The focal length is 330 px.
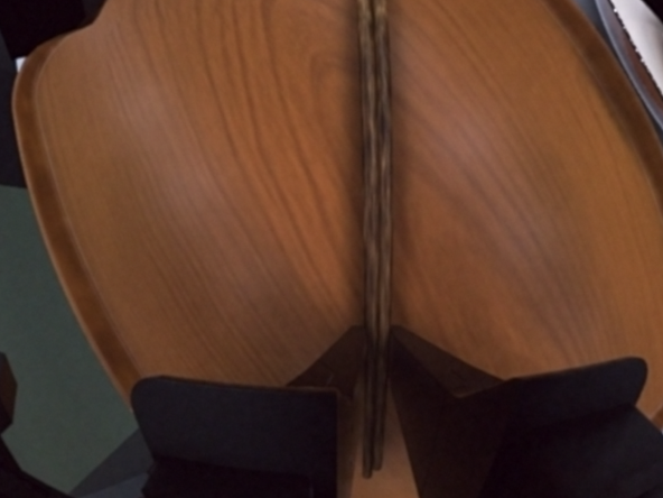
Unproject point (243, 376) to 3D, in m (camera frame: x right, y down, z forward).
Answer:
(-0.034, 0.048, 0.117)

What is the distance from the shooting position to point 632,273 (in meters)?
0.109

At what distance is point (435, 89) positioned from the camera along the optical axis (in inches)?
4.36

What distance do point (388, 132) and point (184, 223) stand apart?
3.13 inches

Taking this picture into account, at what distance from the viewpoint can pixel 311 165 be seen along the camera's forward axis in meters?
0.114

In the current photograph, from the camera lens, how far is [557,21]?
106mm

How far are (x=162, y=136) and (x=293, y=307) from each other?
0.278 ft

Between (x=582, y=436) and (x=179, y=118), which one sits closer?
(x=582, y=436)

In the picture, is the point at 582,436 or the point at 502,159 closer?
the point at 582,436

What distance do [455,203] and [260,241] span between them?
0.230 ft

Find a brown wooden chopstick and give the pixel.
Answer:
[365,88]

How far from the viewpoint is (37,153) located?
0.379 feet

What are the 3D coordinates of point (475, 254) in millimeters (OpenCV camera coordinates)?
(52, 2, 112)

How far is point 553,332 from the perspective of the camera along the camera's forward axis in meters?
0.112

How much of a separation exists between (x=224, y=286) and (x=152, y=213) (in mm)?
41

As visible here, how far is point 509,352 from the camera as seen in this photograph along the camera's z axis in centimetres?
11.3

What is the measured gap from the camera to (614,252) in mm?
109
